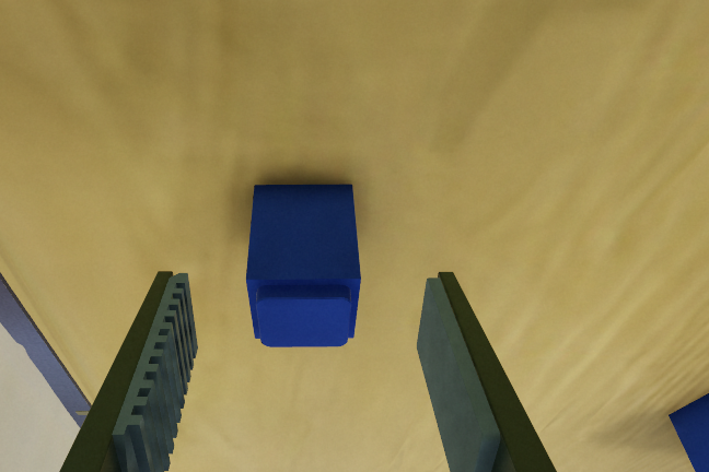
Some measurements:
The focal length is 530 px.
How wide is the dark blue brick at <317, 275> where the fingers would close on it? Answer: 1.2 inches.
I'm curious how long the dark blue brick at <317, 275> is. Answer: 2.0 inches.
